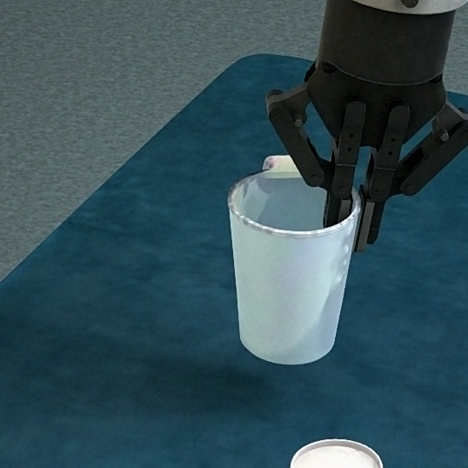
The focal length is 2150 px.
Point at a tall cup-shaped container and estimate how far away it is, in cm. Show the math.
Location: (278, 252)
Edges: (233, 249), (347, 272)
Apparent size = sqrt((347 - 233)^2 + (272 - 249)^2) = 116 px
Physical size: about 7.2 cm
Depth = focal length * physical size / apparent size = 2150 * 7.2 / 116 = 133.4 cm
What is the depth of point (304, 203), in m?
1.346
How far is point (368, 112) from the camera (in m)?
1.269
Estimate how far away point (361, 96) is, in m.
1.262
